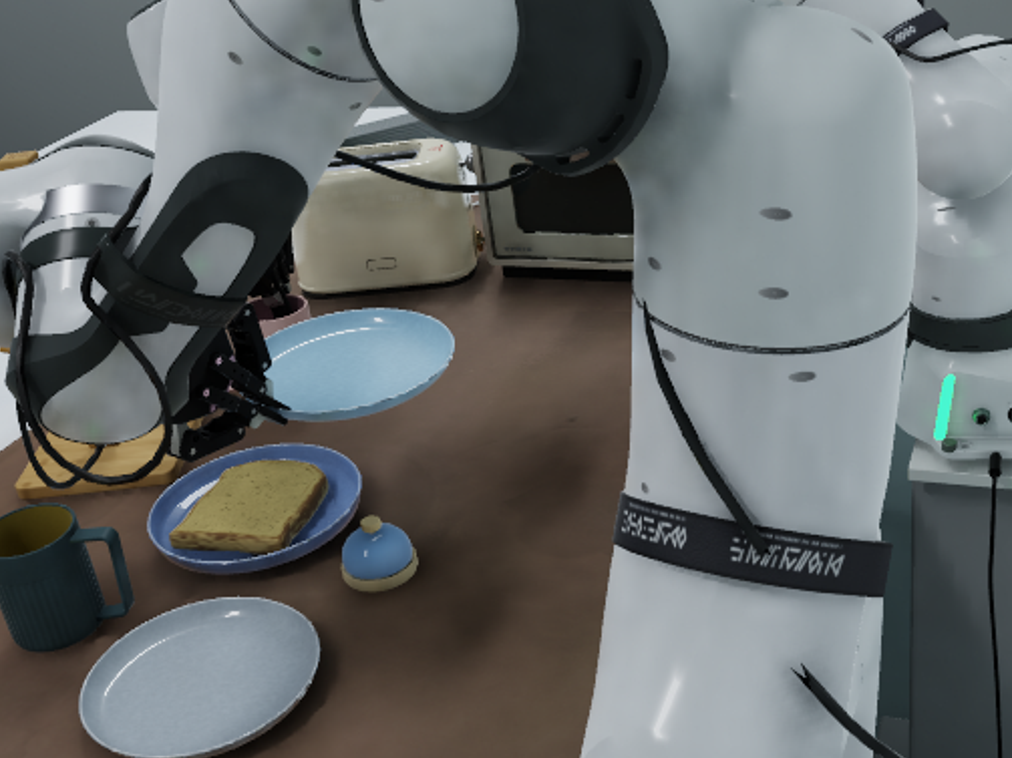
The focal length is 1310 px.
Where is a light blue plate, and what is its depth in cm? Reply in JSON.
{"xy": [351, 360], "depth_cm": 112.5}
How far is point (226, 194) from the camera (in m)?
0.606
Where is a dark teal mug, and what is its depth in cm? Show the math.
Position in the image: (39, 590)
Edge pixels: (32, 504), (85, 637)
Size in pixels = √((85 − 32)² + (637 − 504)²) = 143 px
Physical size ≈ 12.1 cm
Depth = focal length × physical size ÷ size in pixels = 1310 × 12.1 ÷ 143 = 110.8 cm
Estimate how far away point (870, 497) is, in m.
0.532
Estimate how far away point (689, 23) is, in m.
0.458
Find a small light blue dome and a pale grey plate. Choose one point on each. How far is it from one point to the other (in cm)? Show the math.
Small light blue dome: at (393, 563), depth ≈ 109.6 cm
Pale grey plate: at (188, 688), depth ≈ 101.6 cm
Difference in the image plane ≈ 17.6 cm
Depth difference = 109.6 − 101.6 = 8.0 cm
Straight-line distance = √(difference in the image plane² + depth difference²) = √(17.6² + 8.0²) = 19.3 cm
